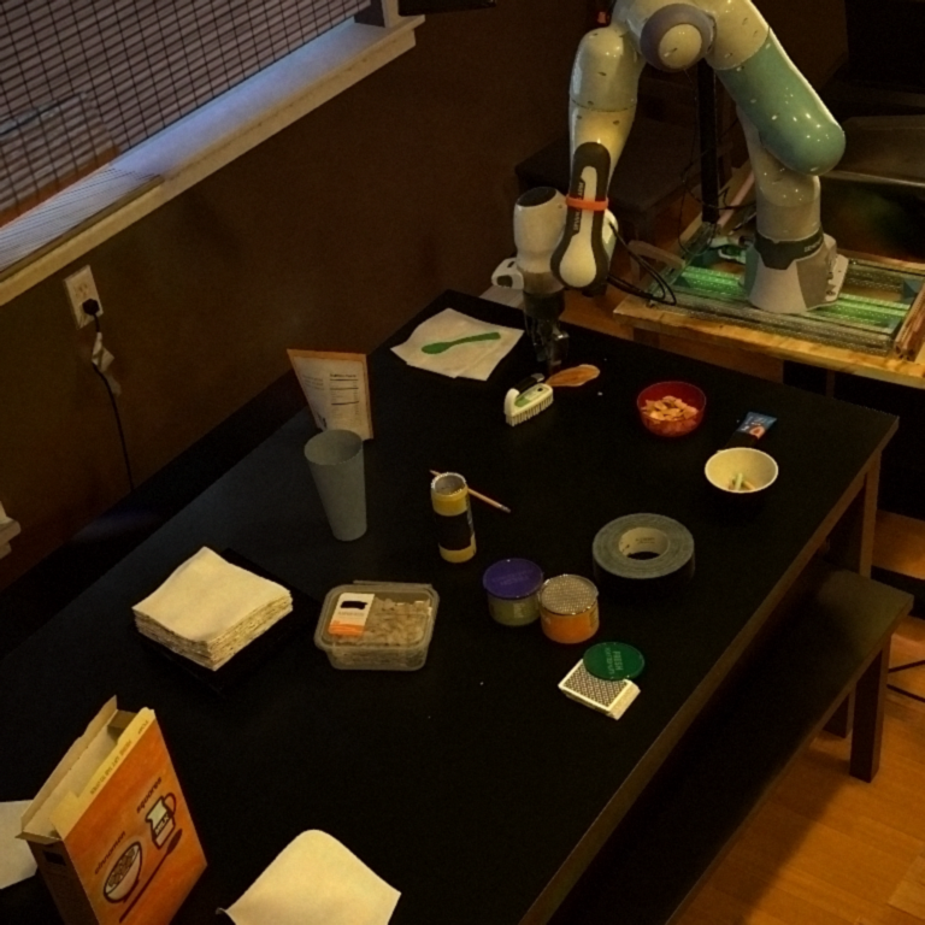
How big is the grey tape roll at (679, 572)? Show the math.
True size ≈ 15.2 cm
Opposite edges: (592, 557), (693, 557)
Size in pixels = 693 − 592 = 101 px
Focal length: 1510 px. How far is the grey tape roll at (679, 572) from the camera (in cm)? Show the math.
Distance from the camera = focal length × true size / size in pixels = 1510 × 15.2 / 101 = 227.2 cm
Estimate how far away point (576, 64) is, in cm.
240.9
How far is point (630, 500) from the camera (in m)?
2.477
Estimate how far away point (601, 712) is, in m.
2.115
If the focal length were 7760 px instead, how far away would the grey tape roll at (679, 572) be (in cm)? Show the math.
Distance from the camera = focal length × true size / size in pixels = 7760 × 15.2 / 101 = 1167.8 cm
